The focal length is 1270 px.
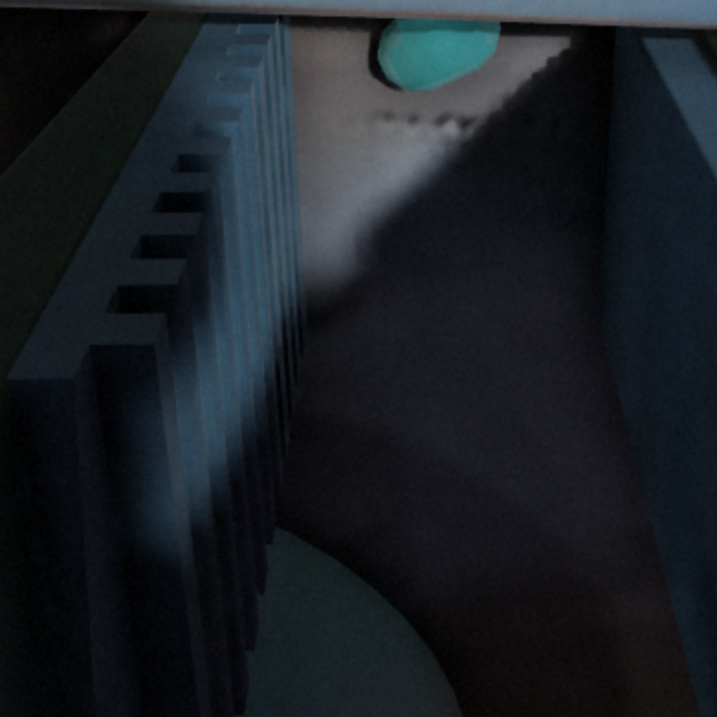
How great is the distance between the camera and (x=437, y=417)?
93 millimetres

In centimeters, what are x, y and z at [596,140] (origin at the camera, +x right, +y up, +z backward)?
(1.6, 1.4, -8.1)

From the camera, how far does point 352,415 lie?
9.3 cm

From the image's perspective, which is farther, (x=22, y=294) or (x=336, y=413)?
(x=336, y=413)

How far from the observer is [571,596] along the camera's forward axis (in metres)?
0.101

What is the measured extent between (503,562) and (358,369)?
21 mm

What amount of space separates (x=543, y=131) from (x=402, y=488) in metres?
0.030

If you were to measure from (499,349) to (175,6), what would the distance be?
36mm

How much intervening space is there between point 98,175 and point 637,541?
0.060 meters

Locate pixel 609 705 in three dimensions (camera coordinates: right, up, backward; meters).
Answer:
(0.021, -0.029, -0.107)

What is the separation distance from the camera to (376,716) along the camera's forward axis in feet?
0.297

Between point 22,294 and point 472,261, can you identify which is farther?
point 472,261

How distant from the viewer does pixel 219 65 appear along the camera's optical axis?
0.212 feet

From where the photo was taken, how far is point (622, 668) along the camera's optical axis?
10.5cm

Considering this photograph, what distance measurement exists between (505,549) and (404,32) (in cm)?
4.3

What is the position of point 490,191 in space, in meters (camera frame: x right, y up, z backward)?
(0.009, 0.011, -0.084)

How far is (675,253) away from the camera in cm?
6.0

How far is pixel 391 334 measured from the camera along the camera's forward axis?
89 mm

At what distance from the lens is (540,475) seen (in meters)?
0.095

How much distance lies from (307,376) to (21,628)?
0.053 m
